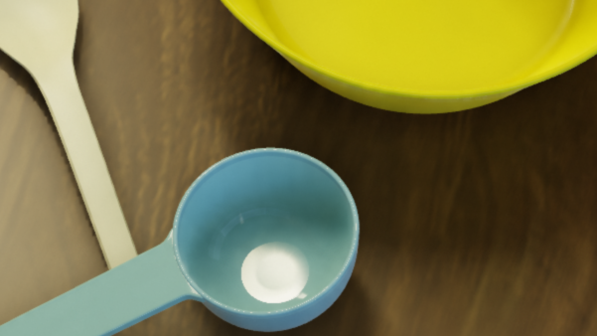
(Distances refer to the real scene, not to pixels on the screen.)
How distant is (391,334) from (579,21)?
0.434ft

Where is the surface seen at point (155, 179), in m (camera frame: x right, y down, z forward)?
(-0.048, 0.004, 1.338)

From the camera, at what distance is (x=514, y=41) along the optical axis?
1.365 meters

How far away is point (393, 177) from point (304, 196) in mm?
40

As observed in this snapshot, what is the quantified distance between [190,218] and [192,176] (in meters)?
0.036

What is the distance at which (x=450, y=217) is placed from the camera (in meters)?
1.337

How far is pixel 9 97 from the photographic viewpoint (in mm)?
1350

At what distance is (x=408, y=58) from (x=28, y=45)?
0.428ft

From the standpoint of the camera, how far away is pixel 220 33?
4.483 feet

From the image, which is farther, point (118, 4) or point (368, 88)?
point (118, 4)

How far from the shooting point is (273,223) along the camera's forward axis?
4.347 ft

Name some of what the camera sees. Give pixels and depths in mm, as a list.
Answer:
- light blue measuring scoop [266, 205]: 1323 mm

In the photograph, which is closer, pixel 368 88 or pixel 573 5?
pixel 368 88

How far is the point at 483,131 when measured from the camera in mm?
1353

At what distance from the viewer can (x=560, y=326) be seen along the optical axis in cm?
132.0

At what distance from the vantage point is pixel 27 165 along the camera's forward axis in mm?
1338

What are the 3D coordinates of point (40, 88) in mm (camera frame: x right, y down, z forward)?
(-87, -27, 1341)
